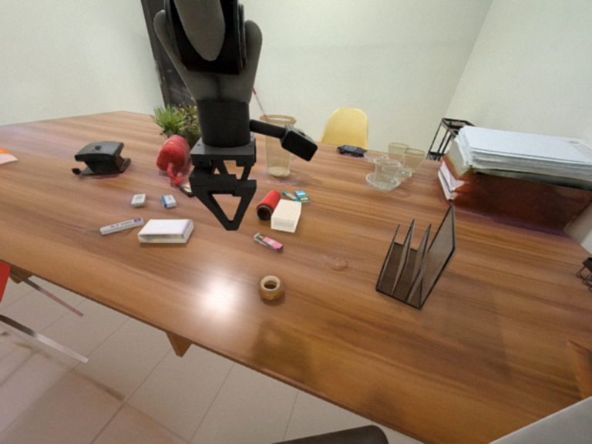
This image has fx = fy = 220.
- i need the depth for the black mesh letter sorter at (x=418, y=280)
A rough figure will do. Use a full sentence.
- The estimated depth of the black mesh letter sorter at (x=418, y=280) from the camera is 39 centimeters.
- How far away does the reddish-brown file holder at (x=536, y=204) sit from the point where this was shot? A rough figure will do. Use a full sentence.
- The camera is separated from the reddish-brown file holder at (x=536, y=204) by 66 centimeters.
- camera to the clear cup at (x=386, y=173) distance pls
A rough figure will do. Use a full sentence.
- The distance from the camera to the clear cup at (x=386, y=173) is 76 centimeters.
